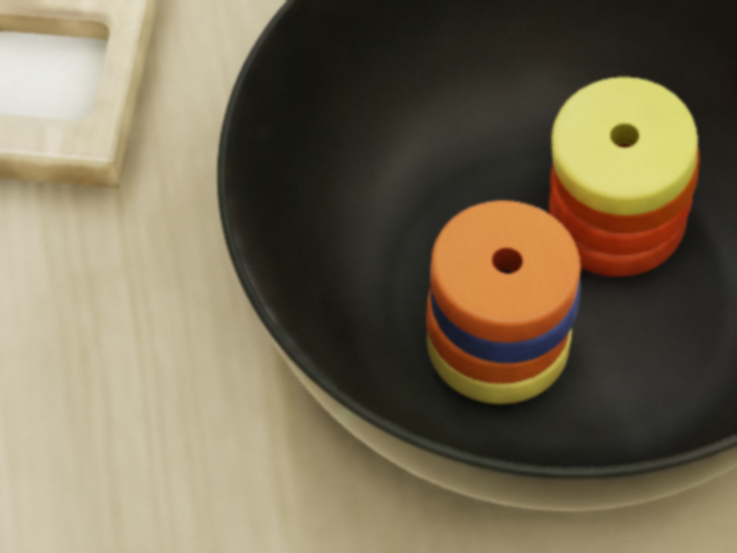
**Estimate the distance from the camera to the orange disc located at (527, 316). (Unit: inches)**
23.1

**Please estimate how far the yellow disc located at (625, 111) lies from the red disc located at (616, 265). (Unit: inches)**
1.7

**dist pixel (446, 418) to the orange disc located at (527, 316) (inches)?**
1.9

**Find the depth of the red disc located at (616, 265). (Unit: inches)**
25.0

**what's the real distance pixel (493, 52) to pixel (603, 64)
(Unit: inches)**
1.2

